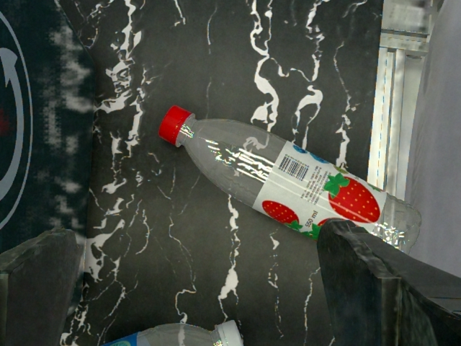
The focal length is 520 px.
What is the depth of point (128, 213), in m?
0.478
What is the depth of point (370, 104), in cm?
49.1
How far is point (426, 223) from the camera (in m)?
0.468
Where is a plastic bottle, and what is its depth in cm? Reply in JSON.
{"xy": [296, 177], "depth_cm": 41.6}
